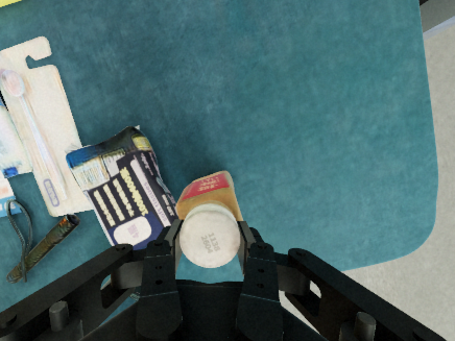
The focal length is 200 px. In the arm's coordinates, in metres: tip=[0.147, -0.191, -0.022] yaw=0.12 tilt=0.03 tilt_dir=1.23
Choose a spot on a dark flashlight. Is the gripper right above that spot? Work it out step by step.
Dark flashlight: at (43, 247)
Where the gripper would land: (209, 230)
Error right in the image ~ -0.235 m
Error up in the image ~ -0.078 m
Image right, in the arm's axes = (cos(yaw), sin(yaw)) = (cos(0.12), sin(0.12)) = (0.993, 0.120)
Image up, in the arm's axes = (-sin(yaw), cos(yaw)) = (-0.120, 0.993)
Move = error right * image right + error up * image up = -0.235 * (0.993, 0.120) + (-0.078) * (-0.120, 0.993) = (-0.224, -0.106) m
New position = tip + move = (0.147, -0.191) + (-0.224, -0.106) = (-0.077, -0.297) m
Length of the move = sqrt((-0.224)**2 + (-0.106)**2) = 0.248 m
Lined up (within 0.02 m)? 0.248 >= 0.02, so no
